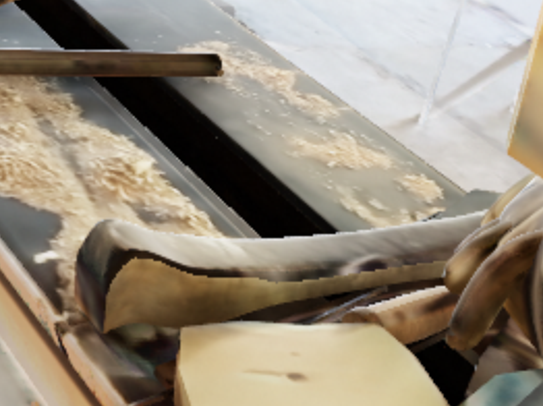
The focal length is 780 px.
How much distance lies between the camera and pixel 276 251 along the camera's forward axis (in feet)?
1.466

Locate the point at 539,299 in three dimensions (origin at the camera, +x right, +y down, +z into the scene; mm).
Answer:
(126, 45, 352)

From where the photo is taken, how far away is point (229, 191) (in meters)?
0.745

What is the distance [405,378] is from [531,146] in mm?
151

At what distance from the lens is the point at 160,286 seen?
400 millimetres

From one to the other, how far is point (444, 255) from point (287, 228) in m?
0.220

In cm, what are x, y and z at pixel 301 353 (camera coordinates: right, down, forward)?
(1.5, 7.3, 37.4)

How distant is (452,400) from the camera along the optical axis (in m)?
0.559

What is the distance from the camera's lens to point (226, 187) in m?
0.747

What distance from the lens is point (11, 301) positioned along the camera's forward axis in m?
0.668

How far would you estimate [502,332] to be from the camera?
0.448 meters

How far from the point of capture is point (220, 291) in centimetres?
41.2
